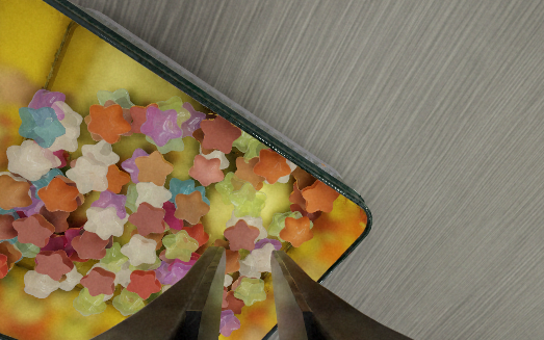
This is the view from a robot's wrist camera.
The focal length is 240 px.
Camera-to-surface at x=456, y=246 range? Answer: 186 millimetres
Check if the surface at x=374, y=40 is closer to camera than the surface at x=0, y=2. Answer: no
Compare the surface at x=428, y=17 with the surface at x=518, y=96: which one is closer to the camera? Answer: the surface at x=428, y=17
